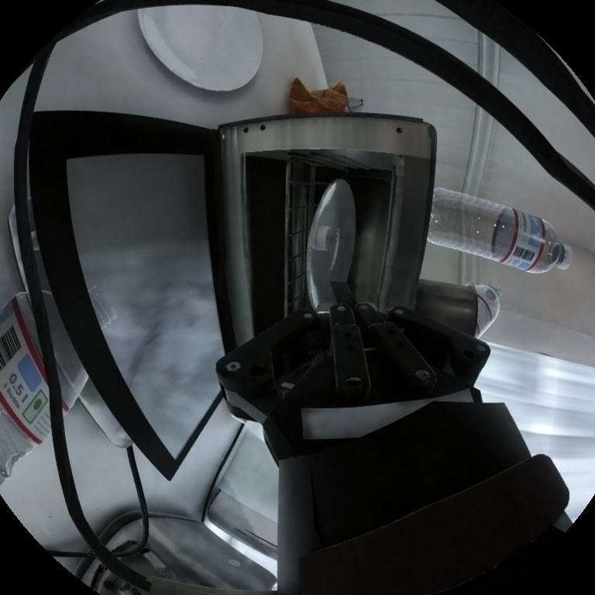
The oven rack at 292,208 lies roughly 9.1 centimeters from the fingertips.
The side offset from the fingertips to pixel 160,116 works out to 14.0 centimeters left.
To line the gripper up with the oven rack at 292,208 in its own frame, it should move 2.9 centimeters left and 5.2 centimeters up.
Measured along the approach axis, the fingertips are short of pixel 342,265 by 18.7 centimeters.
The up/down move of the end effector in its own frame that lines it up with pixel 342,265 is 4.3 centimeters down.
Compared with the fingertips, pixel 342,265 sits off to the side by 4.8 centimeters right.
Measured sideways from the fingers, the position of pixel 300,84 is 1.4 centimeters left.
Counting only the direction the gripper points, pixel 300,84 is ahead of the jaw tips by 24.2 centimeters.
